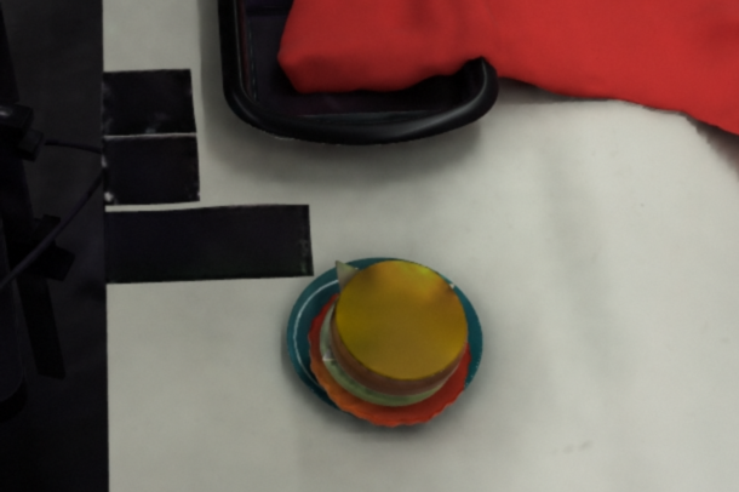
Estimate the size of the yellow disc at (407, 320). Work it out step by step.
Real size ~ 6.4 cm
Endpoints: (335, 320), (466, 320)
Apparent size = 466 - 335 = 131 px
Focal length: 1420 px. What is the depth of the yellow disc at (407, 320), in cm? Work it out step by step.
Distance = focal length * real size / apparent size = 1420 * 6.4 / 131 = 69.4 cm
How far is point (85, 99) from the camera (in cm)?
185.1
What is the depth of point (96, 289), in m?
1.680
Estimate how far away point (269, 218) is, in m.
0.770
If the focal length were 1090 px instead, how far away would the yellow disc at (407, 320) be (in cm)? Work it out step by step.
Distance = focal length * real size / apparent size = 1090 * 6.4 / 131 = 53.3 cm
